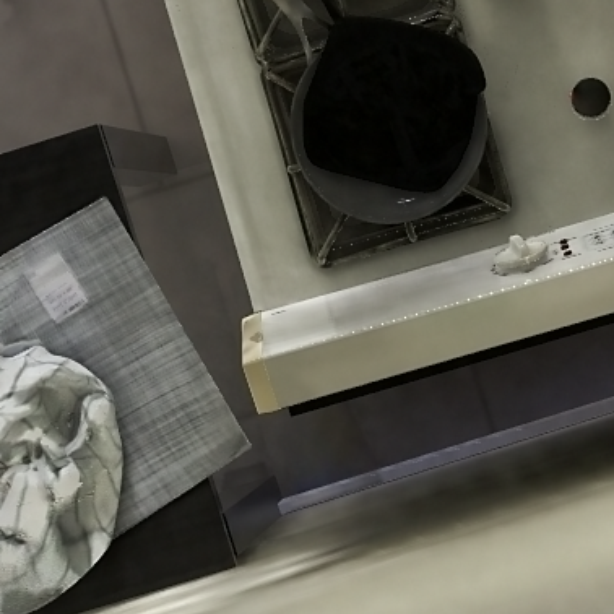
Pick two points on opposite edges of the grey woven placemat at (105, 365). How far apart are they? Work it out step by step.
Physical span ≈ 32.2 cm
Opposite edges: (32, 239), (180, 493)
Span in pixels = √((180 - 32)² + (493 - 239)²) = 294 px
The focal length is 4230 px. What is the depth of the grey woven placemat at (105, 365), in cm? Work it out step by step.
Depth = focal length × physical span / span in pixels = 4230 × 32.2 / 294 = 463.3 cm
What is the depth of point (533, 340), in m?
4.482
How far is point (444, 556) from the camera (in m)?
3.893
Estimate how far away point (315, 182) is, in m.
4.389
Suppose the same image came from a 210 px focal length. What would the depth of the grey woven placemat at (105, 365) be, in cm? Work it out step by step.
Depth = focal length × physical span / span in pixels = 210 × 32.2 / 294 = 23.0 cm
